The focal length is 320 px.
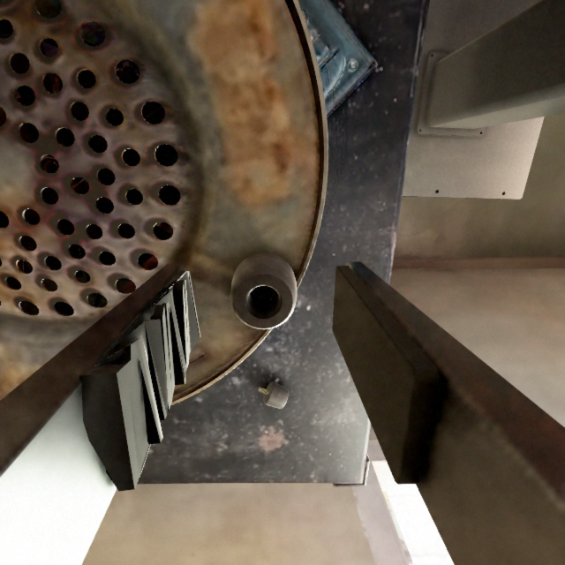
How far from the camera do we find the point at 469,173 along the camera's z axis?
3.026 feet

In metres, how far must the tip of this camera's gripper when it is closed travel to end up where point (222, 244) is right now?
0.028

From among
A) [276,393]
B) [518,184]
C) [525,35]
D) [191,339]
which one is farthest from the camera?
[518,184]

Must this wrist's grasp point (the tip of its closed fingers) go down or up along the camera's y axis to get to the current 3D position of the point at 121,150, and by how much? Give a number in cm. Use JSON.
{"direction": "up", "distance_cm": 4.2}

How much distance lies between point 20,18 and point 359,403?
12.95 inches

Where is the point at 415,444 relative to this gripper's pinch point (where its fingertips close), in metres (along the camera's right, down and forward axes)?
(0.022, 0.017, -0.043)

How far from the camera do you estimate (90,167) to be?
0.296 feet

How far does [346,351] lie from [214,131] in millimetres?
71

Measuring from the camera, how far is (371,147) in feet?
0.805

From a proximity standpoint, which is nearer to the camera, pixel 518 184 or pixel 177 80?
pixel 177 80

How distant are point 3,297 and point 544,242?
1.863 metres

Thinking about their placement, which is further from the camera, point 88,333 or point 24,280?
point 24,280

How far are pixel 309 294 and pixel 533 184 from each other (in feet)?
5.114

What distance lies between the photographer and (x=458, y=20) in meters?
0.796

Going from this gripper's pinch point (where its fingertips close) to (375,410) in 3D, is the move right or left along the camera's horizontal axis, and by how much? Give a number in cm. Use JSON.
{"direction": "right", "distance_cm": 2.0}

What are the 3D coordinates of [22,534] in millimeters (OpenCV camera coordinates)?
(-23, 22, 28)

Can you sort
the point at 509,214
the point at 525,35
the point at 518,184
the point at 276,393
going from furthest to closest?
1. the point at 509,214
2. the point at 518,184
3. the point at 525,35
4. the point at 276,393

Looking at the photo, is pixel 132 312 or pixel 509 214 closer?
pixel 132 312

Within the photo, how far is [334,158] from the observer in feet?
0.812

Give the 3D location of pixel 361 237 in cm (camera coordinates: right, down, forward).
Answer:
(6.5, -3.7, 26.6)

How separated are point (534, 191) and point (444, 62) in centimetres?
92.6

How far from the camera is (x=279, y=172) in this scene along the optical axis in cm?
9.7

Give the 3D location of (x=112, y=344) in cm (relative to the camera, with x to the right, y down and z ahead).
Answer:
(-2.4, 0.9, 4.5)

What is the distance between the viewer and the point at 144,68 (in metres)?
0.089

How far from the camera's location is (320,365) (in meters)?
0.302

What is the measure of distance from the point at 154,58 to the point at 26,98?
5.4cm

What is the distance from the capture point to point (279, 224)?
0.335 ft
